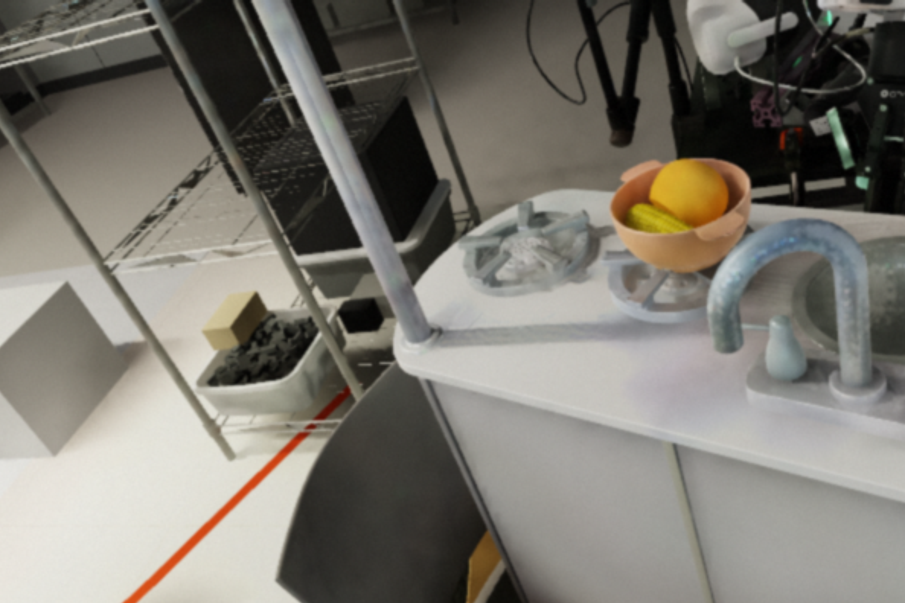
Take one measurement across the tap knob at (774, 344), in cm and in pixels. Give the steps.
Actual size ≈ 4.5 cm
Edges: (766, 324), (791, 380)
Size in pixels = √((791 − 766)² + (380 − 324)²) = 61 px
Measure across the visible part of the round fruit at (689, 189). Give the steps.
Actual size ≈ 6.4 cm
Edges: (660, 173), (725, 210)
Size in pixels = √((725 − 660)² + (210 − 173)²) = 75 px
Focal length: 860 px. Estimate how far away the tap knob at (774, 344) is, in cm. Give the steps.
Distance = focal length × actual size ÷ size in pixels = 860 × 4.5 ÷ 61 = 63.4 cm
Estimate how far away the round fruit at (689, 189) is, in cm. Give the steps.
Distance = focal length × actual size ÷ size in pixels = 860 × 6.4 ÷ 75 = 73.4 cm
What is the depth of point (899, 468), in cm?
55.8
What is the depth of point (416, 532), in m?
0.922
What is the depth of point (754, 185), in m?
1.144
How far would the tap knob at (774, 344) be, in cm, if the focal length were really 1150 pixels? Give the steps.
Distance = focal length × actual size ÷ size in pixels = 1150 × 4.5 ÷ 61 = 84.8 cm
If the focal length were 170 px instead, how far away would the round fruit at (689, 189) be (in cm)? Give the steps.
Distance = focal length × actual size ÷ size in pixels = 170 × 6.4 ÷ 75 = 14.5 cm
